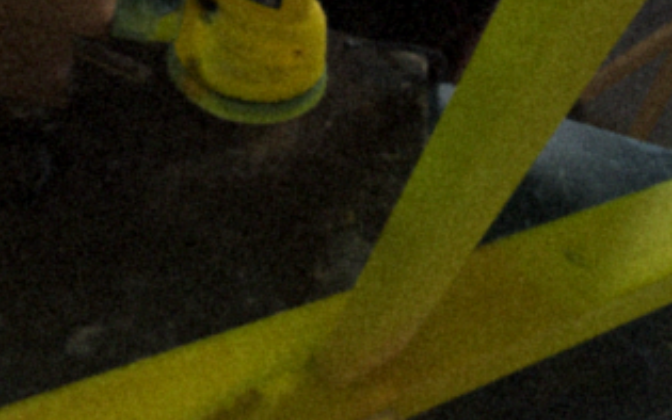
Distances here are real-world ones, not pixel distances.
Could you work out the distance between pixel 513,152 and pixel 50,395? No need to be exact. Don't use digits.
Nineteen centimetres.
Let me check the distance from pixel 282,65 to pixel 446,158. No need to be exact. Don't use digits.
Twenty-three centimetres.
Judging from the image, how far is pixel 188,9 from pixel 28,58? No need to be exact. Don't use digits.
Eleven centimetres.
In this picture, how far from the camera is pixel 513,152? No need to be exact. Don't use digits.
Twenty centimetres.
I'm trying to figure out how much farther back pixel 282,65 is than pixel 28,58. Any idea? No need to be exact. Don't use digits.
Six centimetres.
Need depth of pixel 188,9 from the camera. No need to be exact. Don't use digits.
Thirty-eight centimetres.
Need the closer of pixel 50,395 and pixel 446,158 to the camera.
Pixel 446,158.
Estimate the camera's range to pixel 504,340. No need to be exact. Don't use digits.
Thirty-one centimetres.
